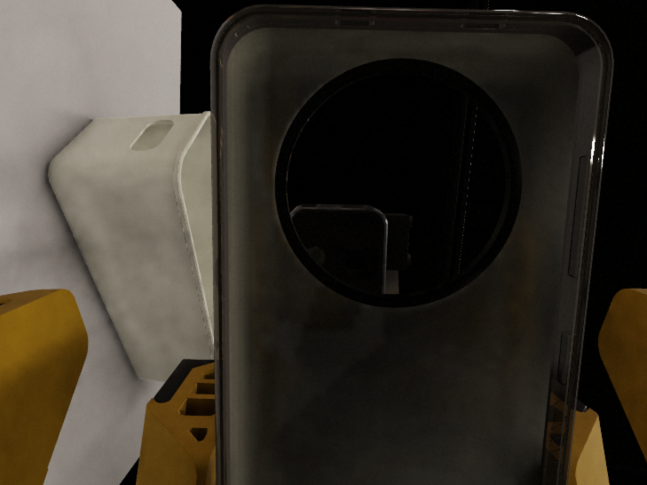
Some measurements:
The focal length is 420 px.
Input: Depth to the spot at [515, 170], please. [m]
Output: 0.091m
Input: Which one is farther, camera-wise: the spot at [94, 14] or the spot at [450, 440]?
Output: The spot at [94, 14]
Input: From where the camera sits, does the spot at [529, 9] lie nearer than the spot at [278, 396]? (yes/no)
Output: No
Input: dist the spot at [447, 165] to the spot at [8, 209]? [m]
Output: 1.110m
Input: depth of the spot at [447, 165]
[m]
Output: 1.200m
